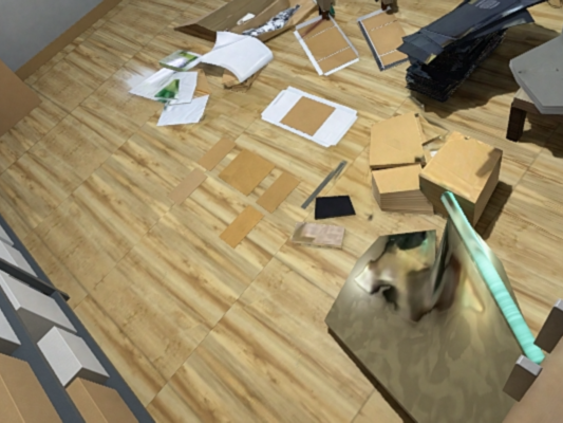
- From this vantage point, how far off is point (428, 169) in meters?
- Roughly 1.52 m from the viewpoint.
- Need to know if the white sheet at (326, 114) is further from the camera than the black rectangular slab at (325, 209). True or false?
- True.
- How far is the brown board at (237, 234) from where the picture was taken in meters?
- About 1.86 m from the camera.
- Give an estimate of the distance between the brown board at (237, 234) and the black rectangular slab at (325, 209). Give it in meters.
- roughly 0.39 m
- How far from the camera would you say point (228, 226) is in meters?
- Around 1.90 m.
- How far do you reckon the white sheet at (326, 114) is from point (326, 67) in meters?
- Straight line: 0.34 m.
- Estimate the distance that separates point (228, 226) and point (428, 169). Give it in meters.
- 0.85 m
